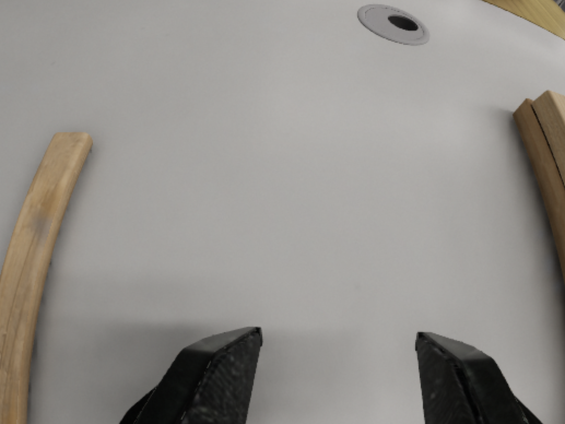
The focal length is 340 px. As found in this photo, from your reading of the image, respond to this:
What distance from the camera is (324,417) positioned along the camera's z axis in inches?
4.26

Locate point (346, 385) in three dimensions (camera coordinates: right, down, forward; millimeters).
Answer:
(23, 65, 115)

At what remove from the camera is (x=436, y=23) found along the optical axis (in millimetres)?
247

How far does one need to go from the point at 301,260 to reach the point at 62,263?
0.106 meters

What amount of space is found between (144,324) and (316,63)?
17.0 cm

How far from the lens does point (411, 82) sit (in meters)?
0.199

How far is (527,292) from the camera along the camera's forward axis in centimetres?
13.7

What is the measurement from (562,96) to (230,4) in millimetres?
243

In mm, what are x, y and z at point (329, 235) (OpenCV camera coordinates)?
(20, 10, 143)

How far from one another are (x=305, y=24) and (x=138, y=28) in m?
0.119

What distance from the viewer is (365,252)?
0.141 metres

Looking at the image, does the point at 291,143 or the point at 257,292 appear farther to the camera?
the point at 291,143

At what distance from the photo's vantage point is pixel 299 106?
178mm

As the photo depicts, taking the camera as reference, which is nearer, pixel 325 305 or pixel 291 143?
pixel 325 305

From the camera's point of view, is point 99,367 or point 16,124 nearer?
point 99,367

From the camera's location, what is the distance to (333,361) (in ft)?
0.390

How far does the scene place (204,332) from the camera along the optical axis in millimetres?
121
